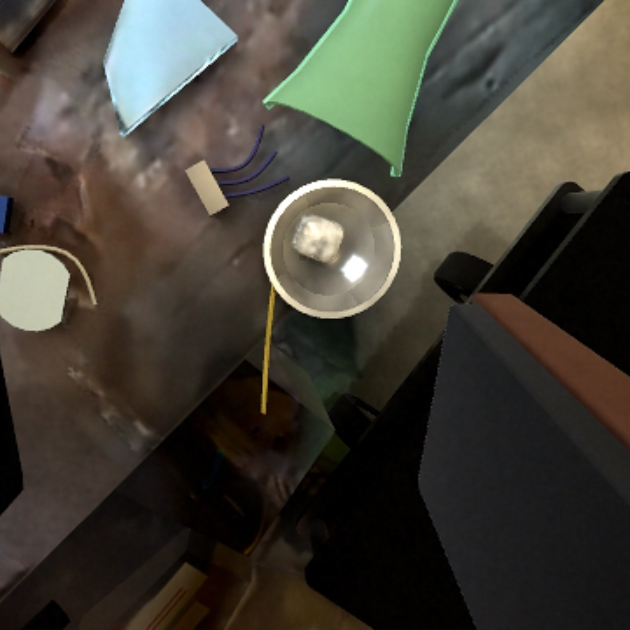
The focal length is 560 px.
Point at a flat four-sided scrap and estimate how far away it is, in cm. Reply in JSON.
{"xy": [146, 32], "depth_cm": 14.8}
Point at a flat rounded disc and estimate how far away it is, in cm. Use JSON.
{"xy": [21, 305], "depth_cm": 15.9}
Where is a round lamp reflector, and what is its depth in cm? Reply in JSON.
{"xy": [329, 251], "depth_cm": 15.4}
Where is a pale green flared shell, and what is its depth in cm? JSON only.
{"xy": [349, 88], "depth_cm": 14.2}
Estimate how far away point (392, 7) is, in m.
0.143
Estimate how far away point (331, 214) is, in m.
0.157
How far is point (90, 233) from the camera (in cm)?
16.0
